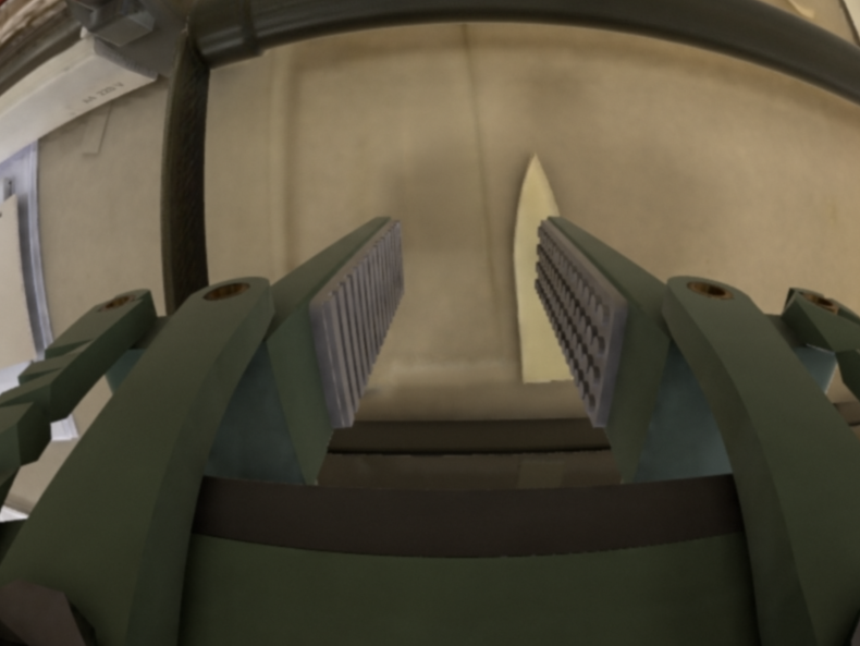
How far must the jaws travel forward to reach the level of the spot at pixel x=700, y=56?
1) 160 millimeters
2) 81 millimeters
2
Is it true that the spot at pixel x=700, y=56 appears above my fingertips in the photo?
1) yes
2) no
1
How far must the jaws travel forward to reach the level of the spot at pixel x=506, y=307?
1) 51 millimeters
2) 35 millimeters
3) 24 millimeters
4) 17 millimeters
1
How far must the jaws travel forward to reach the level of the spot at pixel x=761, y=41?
5 millimeters
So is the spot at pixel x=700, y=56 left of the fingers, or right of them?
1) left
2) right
2
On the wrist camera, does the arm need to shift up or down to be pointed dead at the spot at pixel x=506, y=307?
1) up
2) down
2
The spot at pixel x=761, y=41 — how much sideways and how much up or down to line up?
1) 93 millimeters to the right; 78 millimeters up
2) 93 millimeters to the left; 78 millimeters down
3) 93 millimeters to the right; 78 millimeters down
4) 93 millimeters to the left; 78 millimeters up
1
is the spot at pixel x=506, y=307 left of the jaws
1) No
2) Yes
1
